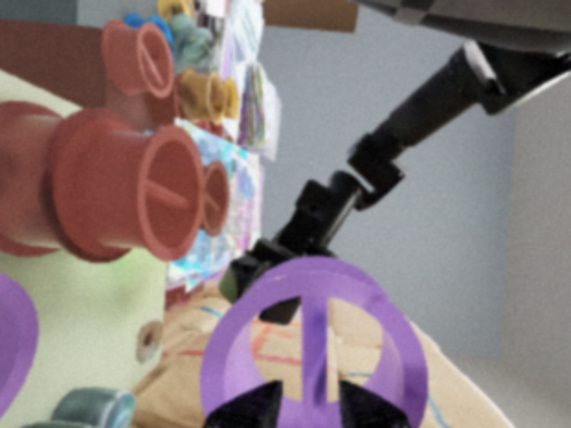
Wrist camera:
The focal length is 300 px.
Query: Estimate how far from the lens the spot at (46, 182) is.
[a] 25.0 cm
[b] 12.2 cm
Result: [a]
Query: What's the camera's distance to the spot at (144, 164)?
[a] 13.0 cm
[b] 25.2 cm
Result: [b]
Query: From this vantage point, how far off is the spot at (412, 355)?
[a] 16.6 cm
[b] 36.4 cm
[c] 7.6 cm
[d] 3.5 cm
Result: [a]
